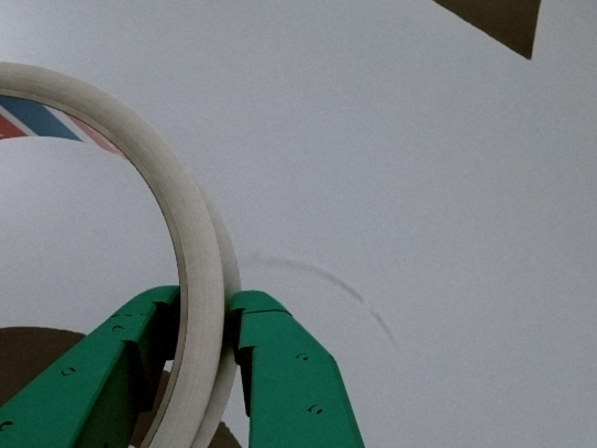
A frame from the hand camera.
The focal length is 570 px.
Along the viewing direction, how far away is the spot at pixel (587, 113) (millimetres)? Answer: 276
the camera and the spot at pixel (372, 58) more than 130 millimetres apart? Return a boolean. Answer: true
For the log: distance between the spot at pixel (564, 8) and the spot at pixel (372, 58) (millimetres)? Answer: 143
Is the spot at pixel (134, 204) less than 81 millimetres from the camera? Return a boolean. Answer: false
